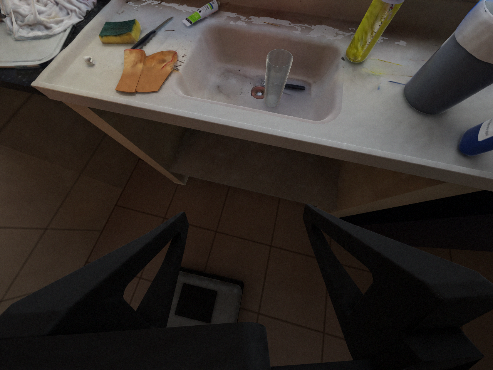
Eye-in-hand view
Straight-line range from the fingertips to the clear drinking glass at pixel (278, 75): 43 cm.
